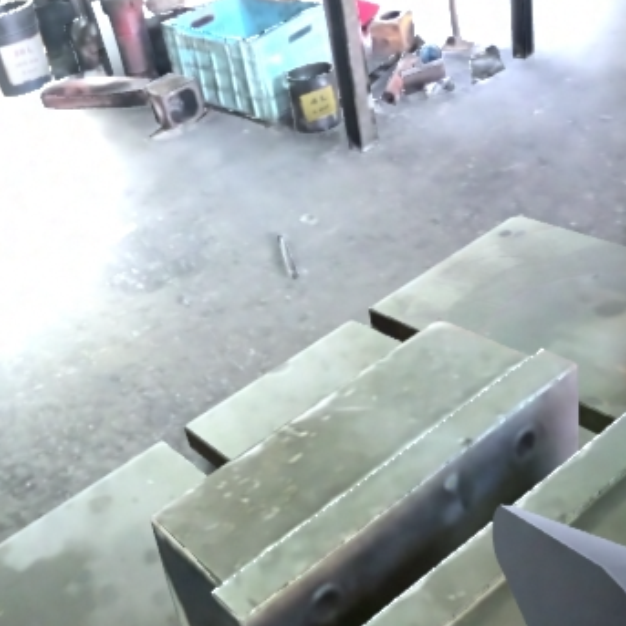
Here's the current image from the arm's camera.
pixel <625, 473> depth estimate (centimeters): 29.2
pixel <267, 519> observed depth (centimeters): 29.8
pixel <606, 570> z-depth (centimeters): 9.0
depth of pixel <183, 497> (centimeters): 31.4
pixel <378, 479> vs pixel <466, 579> farther: pixel <378, 479>
